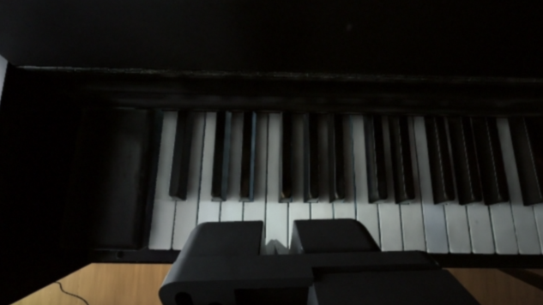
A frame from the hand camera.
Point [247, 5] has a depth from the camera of 3.9 inches.
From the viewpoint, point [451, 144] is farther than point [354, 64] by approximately 2.6 inches.
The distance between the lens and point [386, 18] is 4.1 inches.
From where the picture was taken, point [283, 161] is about 6.9 inches away.
